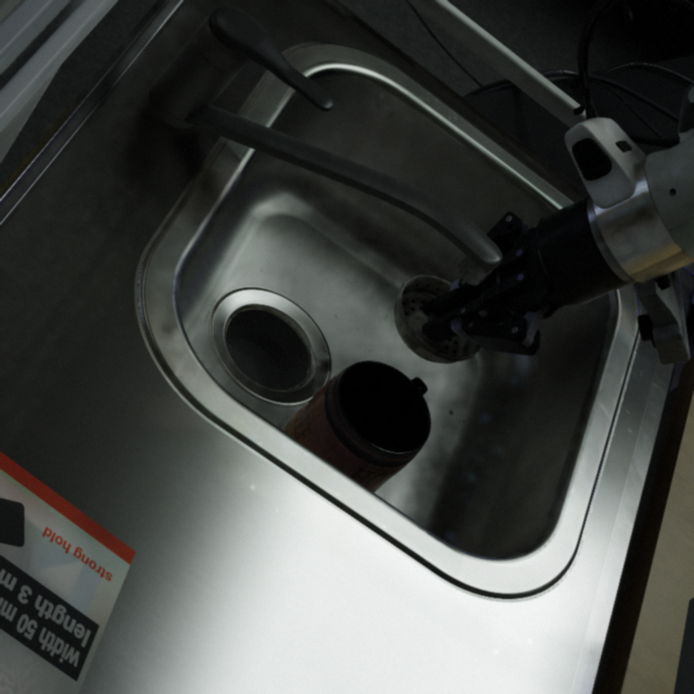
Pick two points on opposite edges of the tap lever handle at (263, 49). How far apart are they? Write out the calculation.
Actual size ≈ 11.1 cm
Opposite edges: (212, 11), (334, 103)
Size in the image = √((334 - 212)² + (103 - 11)²) = 153 px
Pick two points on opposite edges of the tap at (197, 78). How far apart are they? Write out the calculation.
Actual size ≈ 4.4 cm
Opposite edges: (173, 57), (217, 96)
Size in the image = √((217 - 173)² + (96 - 57)²) = 59 px
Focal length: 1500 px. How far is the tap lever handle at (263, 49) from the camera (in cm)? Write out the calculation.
Distance from the camera = focal length · actual size / size in the image = 1500 · 11.1 / 153 = 108.8 cm
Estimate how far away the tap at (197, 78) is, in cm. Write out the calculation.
Distance from the camera = focal length · actual size / size in the image = 1500 · 4.4 / 59 = 111.9 cm
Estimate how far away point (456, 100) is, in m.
1.371
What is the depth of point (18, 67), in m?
1.371
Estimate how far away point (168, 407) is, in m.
1.013
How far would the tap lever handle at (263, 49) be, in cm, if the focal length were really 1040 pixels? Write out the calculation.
Distance from the camera = focal length · actual size / size in the image = 1040 · 11.1 / 153 = 75.5 cm
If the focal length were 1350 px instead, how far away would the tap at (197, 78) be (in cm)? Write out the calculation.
Distance from the camera = focal length · actual size / size in the image = 1350 · 4.4 / 59 = 100.7 cm
